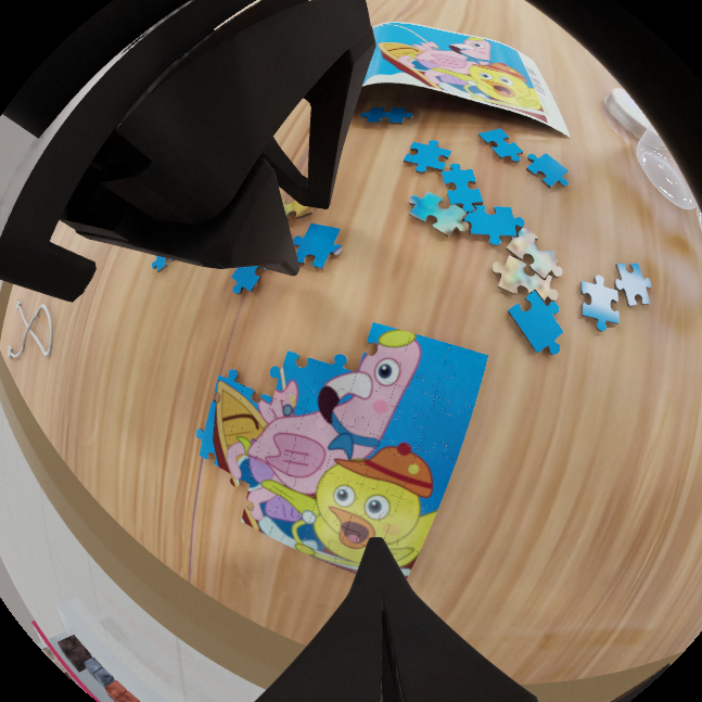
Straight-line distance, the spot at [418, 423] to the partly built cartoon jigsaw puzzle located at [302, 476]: 5.0 cm.
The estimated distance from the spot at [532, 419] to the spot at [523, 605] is 8.8 cm.
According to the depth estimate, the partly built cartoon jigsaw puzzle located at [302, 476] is 11.1 cm from the camera.
